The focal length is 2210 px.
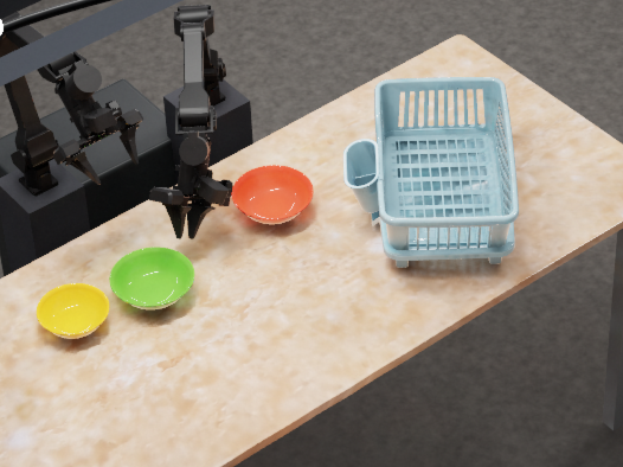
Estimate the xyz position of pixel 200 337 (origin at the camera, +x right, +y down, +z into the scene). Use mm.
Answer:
(-221, 207, 4397)

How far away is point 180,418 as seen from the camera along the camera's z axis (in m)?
4.24

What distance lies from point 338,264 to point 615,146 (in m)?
0.70

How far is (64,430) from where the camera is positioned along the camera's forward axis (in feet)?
13.86

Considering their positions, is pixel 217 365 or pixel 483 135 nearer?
pixel 217 365

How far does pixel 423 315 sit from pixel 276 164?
1.847ft

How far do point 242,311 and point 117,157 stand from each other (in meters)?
0.71

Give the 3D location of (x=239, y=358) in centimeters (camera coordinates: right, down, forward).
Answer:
(-14.1, 24.6, 435.0)

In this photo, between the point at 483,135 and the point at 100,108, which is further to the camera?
the point at 483,135

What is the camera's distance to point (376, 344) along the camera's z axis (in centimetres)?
436.4

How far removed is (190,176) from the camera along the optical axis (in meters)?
4.45

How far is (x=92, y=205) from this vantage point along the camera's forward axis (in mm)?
4989

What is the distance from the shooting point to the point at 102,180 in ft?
16.29

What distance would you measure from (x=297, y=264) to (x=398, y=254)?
0.728 feet

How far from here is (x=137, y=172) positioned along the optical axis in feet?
16.48

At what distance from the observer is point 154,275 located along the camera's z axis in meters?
4.51
